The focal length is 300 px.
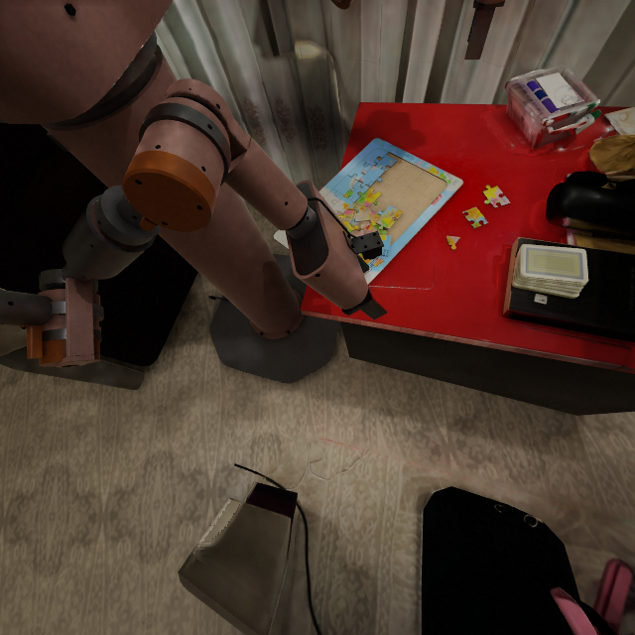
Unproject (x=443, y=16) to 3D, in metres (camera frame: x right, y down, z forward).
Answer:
(0.244, -0.585, 0.578)

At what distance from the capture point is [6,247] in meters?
0.95

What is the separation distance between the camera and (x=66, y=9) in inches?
9.66

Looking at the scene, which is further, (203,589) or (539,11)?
(203,589)

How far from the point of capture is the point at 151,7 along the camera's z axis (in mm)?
312

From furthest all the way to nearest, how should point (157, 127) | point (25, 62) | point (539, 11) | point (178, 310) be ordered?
point (178, 310)
point (539, 11)
point (25, 62)
point (157, 127)

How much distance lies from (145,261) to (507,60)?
40.97 inches

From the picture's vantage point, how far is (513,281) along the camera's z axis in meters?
0.47

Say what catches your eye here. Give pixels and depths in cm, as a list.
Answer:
- clear plastic box (520, 110): 57.2 cm
- puzzle board (430, 188): 59.0 cm
- black glasses case (620, 217): 45.6 cm

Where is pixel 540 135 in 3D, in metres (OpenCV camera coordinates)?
(0.416, -0.340, 0.555)

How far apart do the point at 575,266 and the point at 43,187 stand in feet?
4.94

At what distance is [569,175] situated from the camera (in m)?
0.54

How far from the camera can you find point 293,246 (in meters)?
0.32

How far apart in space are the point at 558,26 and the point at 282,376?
1.03 m

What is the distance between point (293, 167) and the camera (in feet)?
3.62

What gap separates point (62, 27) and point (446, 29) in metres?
0.67

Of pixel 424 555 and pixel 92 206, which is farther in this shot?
pixel 424 555

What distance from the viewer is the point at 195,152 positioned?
188mm
